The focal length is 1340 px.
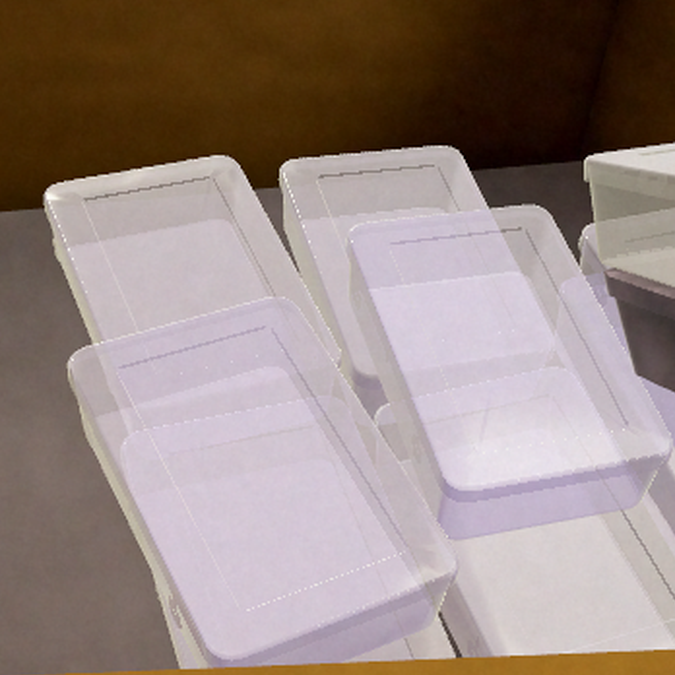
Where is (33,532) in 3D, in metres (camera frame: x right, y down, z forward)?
(-0.130, 0.084, 0.583)

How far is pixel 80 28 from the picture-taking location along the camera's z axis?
684mm

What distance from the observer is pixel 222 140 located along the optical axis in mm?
754

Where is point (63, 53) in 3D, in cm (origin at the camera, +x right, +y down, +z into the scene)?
(-13.6, -14.1, 69.2)

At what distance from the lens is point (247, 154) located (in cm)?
76.4

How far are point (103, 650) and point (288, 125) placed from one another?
0.330 m

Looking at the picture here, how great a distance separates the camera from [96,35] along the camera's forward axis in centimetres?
68.9

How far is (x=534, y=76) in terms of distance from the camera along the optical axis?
30.52 inches

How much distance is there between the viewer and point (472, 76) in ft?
2.507

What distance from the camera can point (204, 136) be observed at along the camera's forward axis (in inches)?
29.48

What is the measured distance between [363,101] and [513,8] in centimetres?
9.6

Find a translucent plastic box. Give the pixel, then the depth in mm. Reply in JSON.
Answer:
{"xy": [231, 553], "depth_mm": 484}

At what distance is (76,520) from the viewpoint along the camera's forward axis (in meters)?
0.589
